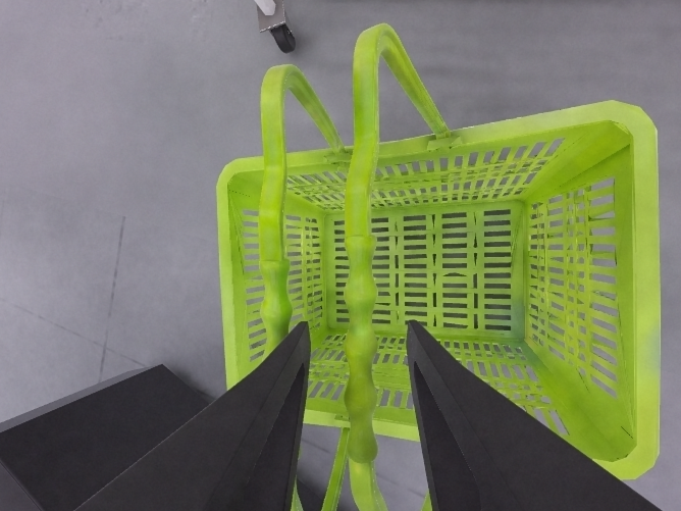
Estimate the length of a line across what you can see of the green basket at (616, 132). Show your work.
Real span ≈ 35.0 cm
Edges: (221, 288), (659, 280)
Span in the image = √((659 - 221)² + (288 - 280)²) = 438 px
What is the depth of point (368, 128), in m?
0.103
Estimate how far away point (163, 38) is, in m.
0.532
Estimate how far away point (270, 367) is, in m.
0.075
